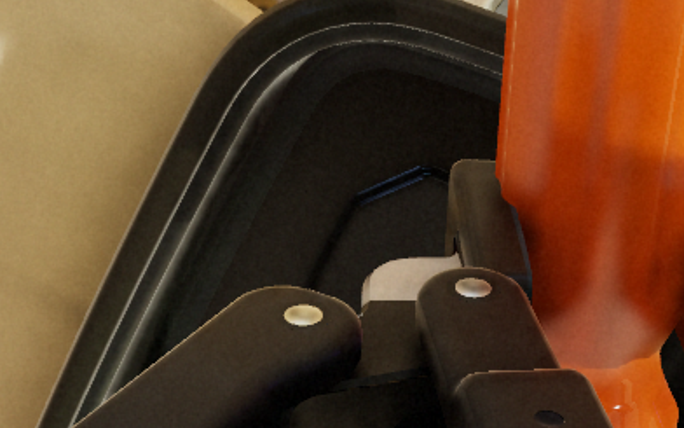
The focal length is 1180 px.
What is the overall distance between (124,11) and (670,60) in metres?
0.141

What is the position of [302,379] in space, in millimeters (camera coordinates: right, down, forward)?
(-4, 16, 114)

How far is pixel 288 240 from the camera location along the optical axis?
0.873 ft

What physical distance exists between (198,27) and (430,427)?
142 mm

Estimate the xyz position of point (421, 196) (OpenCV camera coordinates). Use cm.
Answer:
(1.7, -0.4, 25.8)

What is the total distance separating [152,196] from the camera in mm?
215

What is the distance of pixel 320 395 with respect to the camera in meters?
0.118

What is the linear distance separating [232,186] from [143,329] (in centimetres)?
3.6

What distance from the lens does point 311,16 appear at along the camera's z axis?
200 millimetres

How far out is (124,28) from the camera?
248 millimetres

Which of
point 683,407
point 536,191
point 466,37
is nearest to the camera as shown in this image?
point 536,191

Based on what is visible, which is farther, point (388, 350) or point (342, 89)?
point (342, 89)

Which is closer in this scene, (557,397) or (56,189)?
(557,397)

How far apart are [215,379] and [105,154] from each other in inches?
6.19

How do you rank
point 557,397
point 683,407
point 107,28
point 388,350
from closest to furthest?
point 557,397 < point 388,350 < point 107,28 < point 683,407

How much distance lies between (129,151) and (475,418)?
0.173 metres

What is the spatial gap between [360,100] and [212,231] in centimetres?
4.4

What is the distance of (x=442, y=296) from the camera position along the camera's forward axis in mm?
124

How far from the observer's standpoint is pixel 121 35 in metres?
0.248

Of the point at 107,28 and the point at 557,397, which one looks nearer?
the point at 557,397

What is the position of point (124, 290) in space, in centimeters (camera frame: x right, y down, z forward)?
(-4.1, 1.4, 22.3)

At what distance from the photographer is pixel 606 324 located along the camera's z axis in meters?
0.151

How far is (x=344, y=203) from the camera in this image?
0.860 ft
